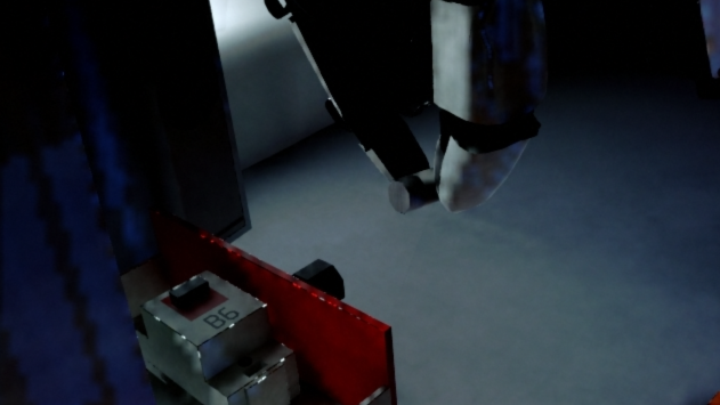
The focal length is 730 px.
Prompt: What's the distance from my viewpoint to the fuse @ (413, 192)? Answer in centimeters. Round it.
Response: 30 cm

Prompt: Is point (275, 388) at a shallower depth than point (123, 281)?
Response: yes

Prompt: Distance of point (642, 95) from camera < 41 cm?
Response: no

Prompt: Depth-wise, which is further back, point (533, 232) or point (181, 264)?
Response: point (533, 232)

